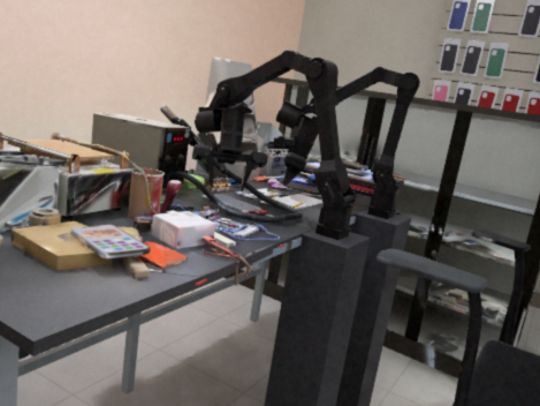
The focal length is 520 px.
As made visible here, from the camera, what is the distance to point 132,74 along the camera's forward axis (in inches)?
98.72

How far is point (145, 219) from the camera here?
3.452 feet

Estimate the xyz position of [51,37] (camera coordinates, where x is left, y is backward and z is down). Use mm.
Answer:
(890, -2099, -672)

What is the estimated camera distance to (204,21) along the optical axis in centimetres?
284.3

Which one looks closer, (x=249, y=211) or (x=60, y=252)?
(x=60, y=252)

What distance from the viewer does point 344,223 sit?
47.57 inches

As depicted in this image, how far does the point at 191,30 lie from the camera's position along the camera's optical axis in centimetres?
277.7

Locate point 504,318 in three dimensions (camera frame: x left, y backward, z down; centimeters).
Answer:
(-91.2, -201.0, 44.9)

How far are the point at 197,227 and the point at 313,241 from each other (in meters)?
0.316

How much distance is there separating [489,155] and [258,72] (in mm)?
1564

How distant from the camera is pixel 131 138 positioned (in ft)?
4.537

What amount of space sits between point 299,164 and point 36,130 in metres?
1.273

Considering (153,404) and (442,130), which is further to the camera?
(442,130)

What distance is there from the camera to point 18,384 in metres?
1.666

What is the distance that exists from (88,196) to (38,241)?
0.764 feet

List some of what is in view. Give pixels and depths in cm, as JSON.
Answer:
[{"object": "brown carton", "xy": [54, 254], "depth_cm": 79.7}, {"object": "white square box", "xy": [169, 230], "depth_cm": 98.3}, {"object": "smartphone", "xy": [98, 241], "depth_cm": 85.0}, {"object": "office chair", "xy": [510, 378], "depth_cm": 126.3}]

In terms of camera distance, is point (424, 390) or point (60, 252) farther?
point (424, 390)

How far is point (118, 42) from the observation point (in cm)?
238.6
